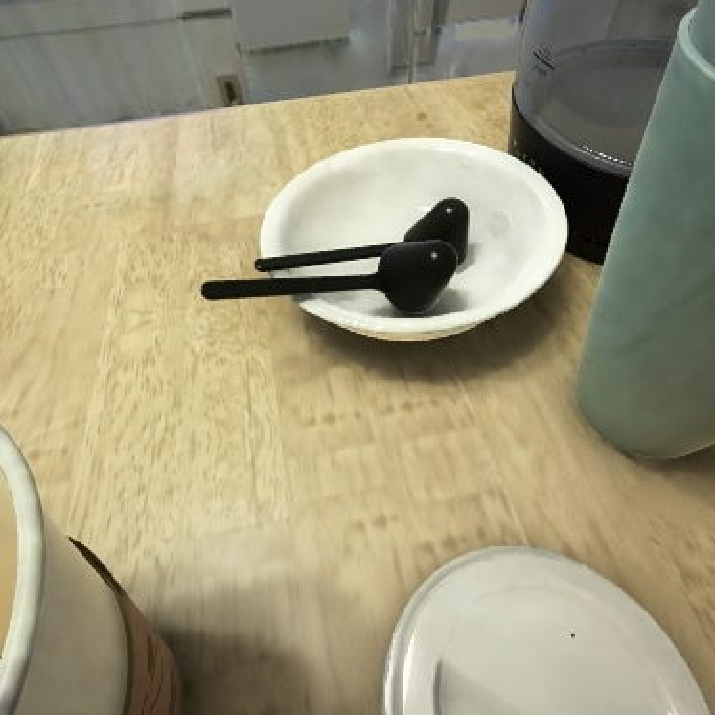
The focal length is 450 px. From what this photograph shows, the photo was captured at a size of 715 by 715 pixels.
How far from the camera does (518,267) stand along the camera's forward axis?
21.2 cm

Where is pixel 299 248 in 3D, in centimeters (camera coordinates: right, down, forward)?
(-2.9, -5.5, 23.1)

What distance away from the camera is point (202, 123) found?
14.18 inches

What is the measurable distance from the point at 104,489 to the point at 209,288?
0.09 m

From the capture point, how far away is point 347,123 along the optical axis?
13.80 inches

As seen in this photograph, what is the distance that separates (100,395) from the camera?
0.20 meters

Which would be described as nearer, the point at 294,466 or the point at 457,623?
the point at 457,623

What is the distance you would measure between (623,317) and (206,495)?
0.16 meters

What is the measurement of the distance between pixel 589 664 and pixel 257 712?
0.10 metres

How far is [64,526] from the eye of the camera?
0.553ft

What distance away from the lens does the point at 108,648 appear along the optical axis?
3.22 inches

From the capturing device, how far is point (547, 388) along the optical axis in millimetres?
197

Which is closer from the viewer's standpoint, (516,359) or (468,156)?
(516,359)

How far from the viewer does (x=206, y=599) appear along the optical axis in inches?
5.96

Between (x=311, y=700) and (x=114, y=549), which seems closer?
(x=311, y=700)

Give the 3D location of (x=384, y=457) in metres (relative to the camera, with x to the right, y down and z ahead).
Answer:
(0.011, 0.040, 0.180)

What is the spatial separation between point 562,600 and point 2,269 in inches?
12.52
